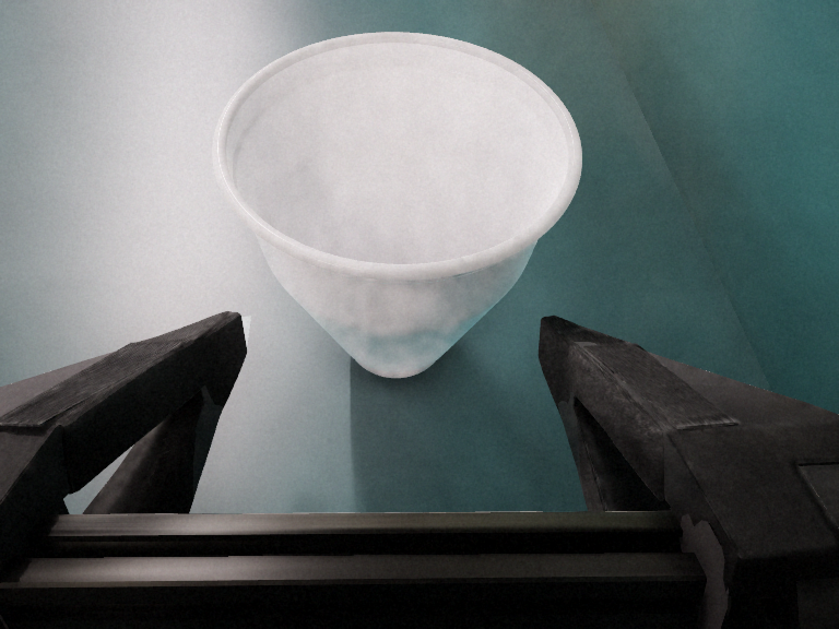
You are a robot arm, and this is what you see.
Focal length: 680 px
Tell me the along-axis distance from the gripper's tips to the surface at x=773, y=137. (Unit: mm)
Approx. 137mm
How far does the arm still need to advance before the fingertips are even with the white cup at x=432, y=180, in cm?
Approx. 5.3cm
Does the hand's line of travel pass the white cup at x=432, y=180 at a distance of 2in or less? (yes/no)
Yes
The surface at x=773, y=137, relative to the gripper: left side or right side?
Right
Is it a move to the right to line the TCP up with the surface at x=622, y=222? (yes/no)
Yes
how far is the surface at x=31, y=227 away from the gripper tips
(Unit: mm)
Approx. 151mm
